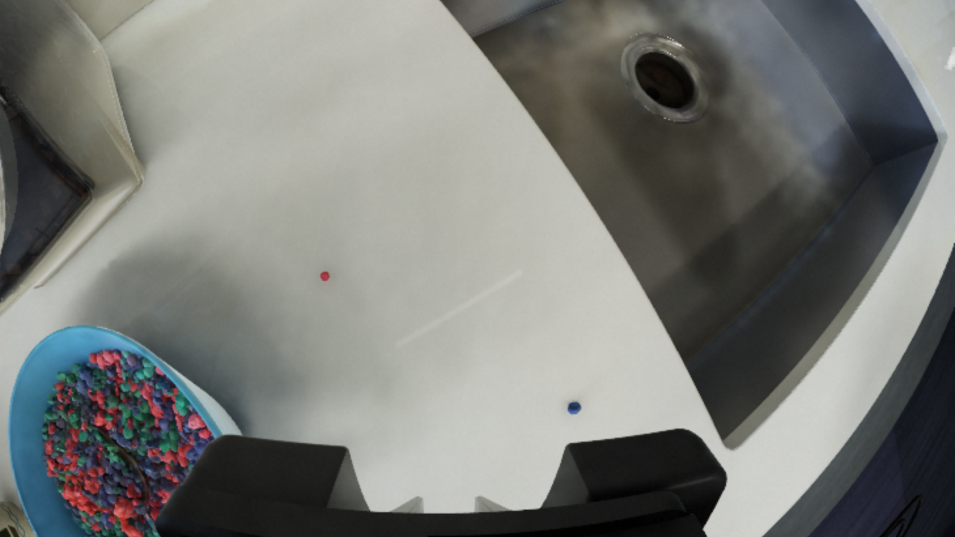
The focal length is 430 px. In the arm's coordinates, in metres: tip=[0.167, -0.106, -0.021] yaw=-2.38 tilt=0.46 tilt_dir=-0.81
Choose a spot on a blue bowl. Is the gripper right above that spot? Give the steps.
Blue bowl: pixel (25, 408)
Where the gripper would land: (446, 456)
Gap right in the picture: about -0.238 m
Gap up in the picture: about 0.007 m
Picture right, in the arm's axes = (cos(yaw), sin(yaw)) = (cos(-2.38), sin(-2.38)) = (-0.724, -0.690)
Picture up, in the arm's axes = (-sin(yaw), cos(yaw)) = (0.690, -0.724)
Move = gap right * picture right + gap up * picture up = -0.238 * (-0.724, -0.690) + 0.007 * (0.690, -0.724) = (0.177, 0.159) m
Goal = tip + move = (0.167, -0.106) + (0.177, 0.159) = (0.344, 0.053) m
Distance to move = sqrt(0.177^2 + 0.159^2) = 0.238 m
Lined up (within 0.02 m)? 0.238 >= 0.02, so no
